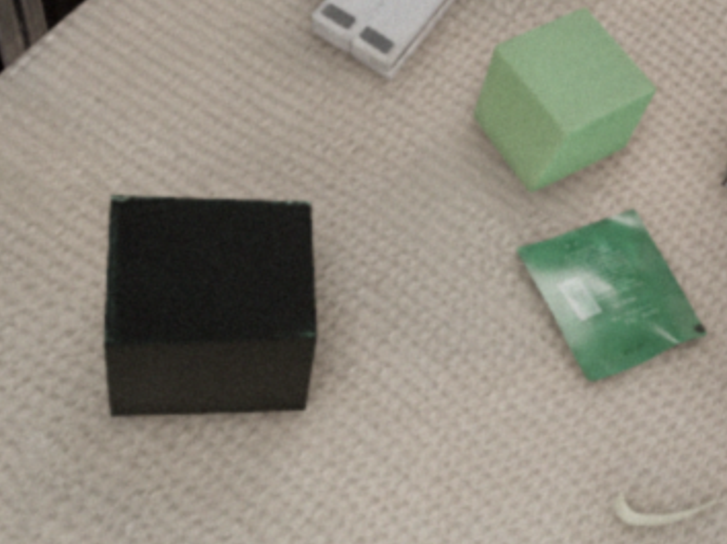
1. Find the distance between the green cube at (541, 93) and the camera.
I'd estimate 715 mm.
2. Find the distance between the green packet at (590, 290) and the camera.
I'd estimate 725 mm.
3. Find the distance between the black box at (185, 304) and the camera.
I'd estimate 594 mm.
4. Find the distance between pixel (111, 235) and the camera.
I'd estimate 608 mm.
5. Find the distance between pixel (261, 249) and the camera.
I'd estimate 616 mm.
6. Find the distance between pixel (658, 304) and the camera.
I'd estimate 728 mm.
7. Work out how far the green packet at (590, 290) is from the green cube at (541, 93).
~121 mm
8. Calculate the distance from the black box at (185, 304) to pixel (270, 210).
Looks like 71 mm.
